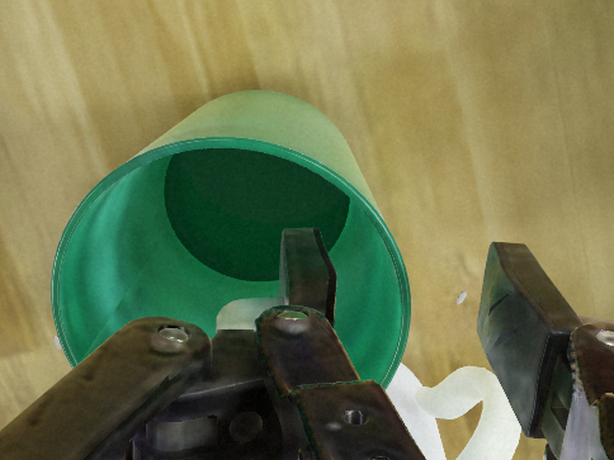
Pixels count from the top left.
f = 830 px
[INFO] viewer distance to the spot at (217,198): 23.9 cm
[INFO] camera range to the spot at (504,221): 25.3 cm
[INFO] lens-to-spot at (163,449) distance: 12.3 cm
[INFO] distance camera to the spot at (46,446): 9.5 cm
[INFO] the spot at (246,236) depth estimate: 24.3 cm
